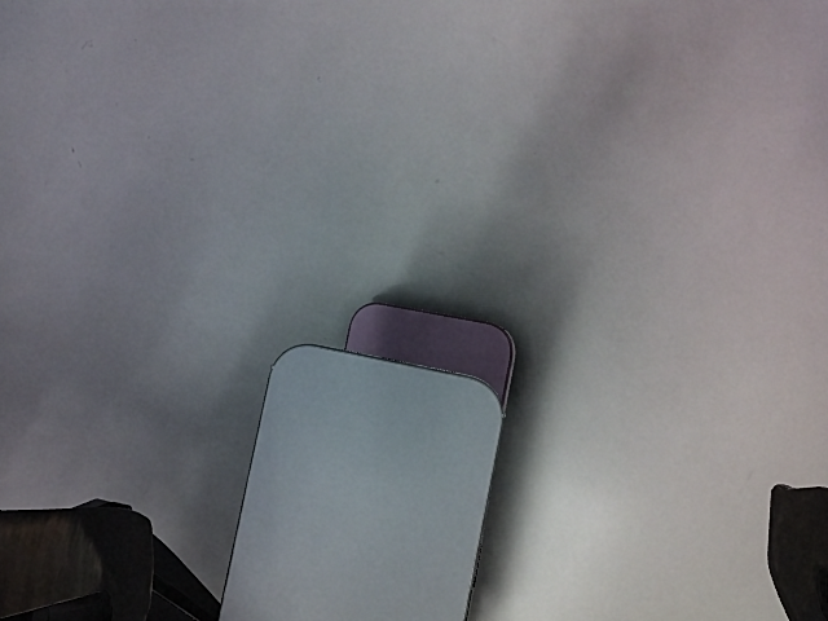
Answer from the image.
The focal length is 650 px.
Operator: For a straight-on approach to pixel [426, 76], what lateral and vertical repositioning does the gripper need first, in inches? Answer in a sentence.
Robot: Translate 0.0 in to the left and 5.0 in up.
Operator: What three-part shift, in the hand's frame, reaches pixel [382, 186], in inches? Reply in plain English.
Robot: To get to pixel [382, 186]: 0.8 in to the left, 3.0 in up and 8.1 in forward.
Operator: How far is the phone at [386, 516] from the end effector fingertips, in inches? Tell me briefly.
Robot: 3.7 in in a straight line.
Operator: From the fingertips, how far forward (along the gripper axis) is pixel [449, 484], in inches? Tell me briefly.
Robot: About 3.5 in.
Operator: Tool tip moves 6 in along its heading. Still short of pixel [426, 76] afterwards? (Y/N)
Robot: Y
